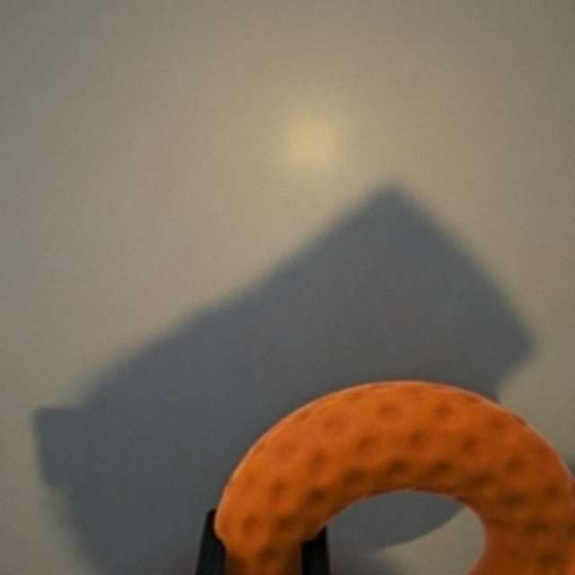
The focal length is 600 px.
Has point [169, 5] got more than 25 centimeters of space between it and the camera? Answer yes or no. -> No.
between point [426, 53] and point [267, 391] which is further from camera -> Point [267, 391].
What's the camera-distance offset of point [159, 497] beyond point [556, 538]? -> Roughly 8.0 centimeters.
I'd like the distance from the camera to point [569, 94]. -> Roughly 17.2 centimeters.
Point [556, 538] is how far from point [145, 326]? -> Roughly 12.7 centimeters.
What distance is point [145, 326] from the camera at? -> Roughly 19.1 centimeters.
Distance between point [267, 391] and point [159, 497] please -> Roughly 5.5 centimeters.
